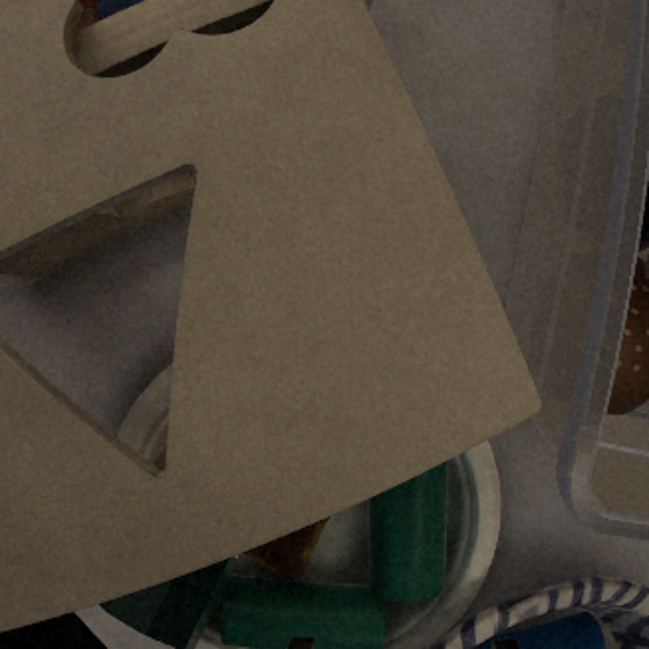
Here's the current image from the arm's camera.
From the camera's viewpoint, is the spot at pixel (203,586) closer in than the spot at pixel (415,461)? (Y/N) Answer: N.
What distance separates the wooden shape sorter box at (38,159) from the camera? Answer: 82 mm.
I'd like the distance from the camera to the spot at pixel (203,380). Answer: 85 mm.
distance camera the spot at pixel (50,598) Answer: 84 mm.
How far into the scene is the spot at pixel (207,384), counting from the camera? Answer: 85 mm.
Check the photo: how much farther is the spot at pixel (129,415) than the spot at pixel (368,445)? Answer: 112 mm.
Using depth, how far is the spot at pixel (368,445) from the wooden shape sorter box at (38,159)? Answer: 70 mm.
